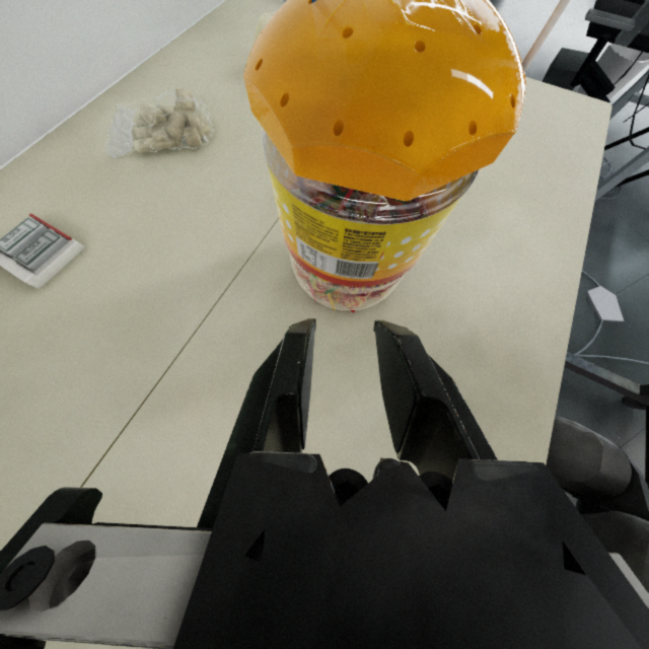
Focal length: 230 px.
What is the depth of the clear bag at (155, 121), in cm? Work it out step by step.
Physical size ≈ 16.3 cm
Opposite edges: (107, 128), (210, 115)
Size in pixels = √((210 - 107)² + (128 - 115)²) = 104 px
Depth = focal length × physical size / size in pixels = 230 × 16.3 / 104 = 36.0 cm
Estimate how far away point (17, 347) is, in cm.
26.7
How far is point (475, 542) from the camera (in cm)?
2.0
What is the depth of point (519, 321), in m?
0.290
